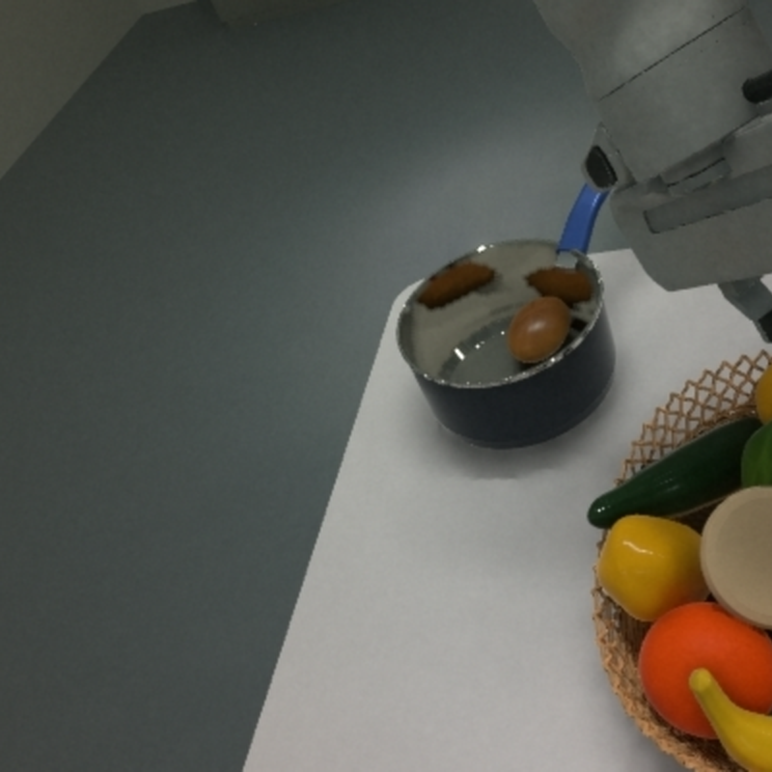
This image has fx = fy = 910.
Tell me how far into the scene the brown oval food at (x=552, y=321) sits, measured from the camera. I need it in cm.
76.5
Looking at the picture, what's the actual width of the brown oval food at (x=552, y=321) in cm?
4.6
What is the length of the brown oval food at (x=552, y=321) at its widest or tallest, whichever is longer in cm?
6.5
From the camera, how far is the dark blue saucepan at (x=454, y=361) in cm?
81.4
